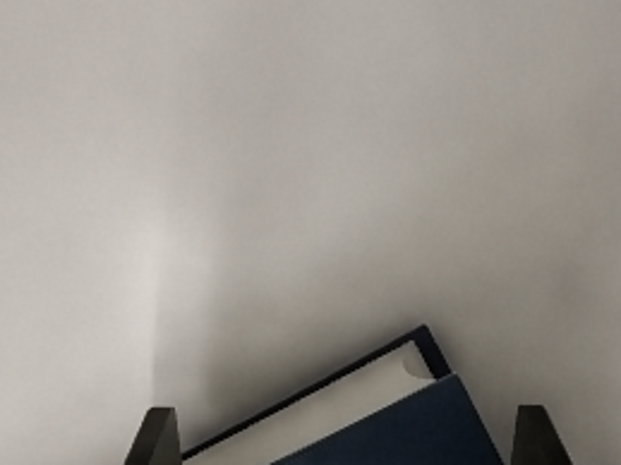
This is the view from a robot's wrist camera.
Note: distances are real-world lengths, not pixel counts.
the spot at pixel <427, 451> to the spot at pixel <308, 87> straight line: 0.101m.
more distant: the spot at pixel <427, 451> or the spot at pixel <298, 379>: The spot at pixel <298, 379>.
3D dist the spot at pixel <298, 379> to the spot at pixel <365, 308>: 0.028m.
